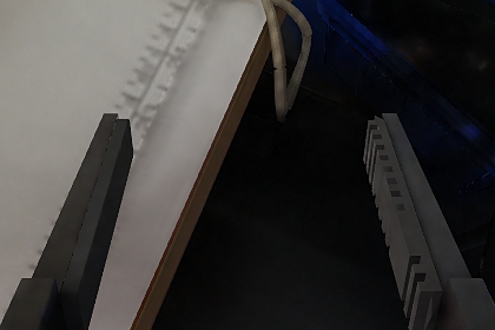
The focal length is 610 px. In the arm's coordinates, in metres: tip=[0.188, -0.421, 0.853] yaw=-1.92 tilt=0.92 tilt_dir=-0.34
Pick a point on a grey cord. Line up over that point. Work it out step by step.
Grey cord: at (284, 104)
Going straight down, the gripper lands at: (248, 296)
Gap right in the image ~ 0.013 m
Gap up in the image ~ 0.032 m
Image right, in the arm's axes = (cos(yaw), sin(yaw)) = (cos(-1.92), sin(-1.92)) = (-0.342, -0.940)
Image up, in the arm's axes = (-sin(yaw), cos(yaw)) = (0.940, -0.342)
Move = gap right * image right + gap up * image up = 0.013 * (-0.342, -0.940) + 0.032 * (0.940, -0.342) = (0.026, -0.023) m
New position = tip + move = (0.188, -0.421) + (0.026, -0.023) = (0.214, -0.444) m
Length of the move = sqrt(0.026**2 + (-0.023)**2) = 0.035 m
Lined up before the move (within 0.02 m)? 0.035 >= 0.02, so no
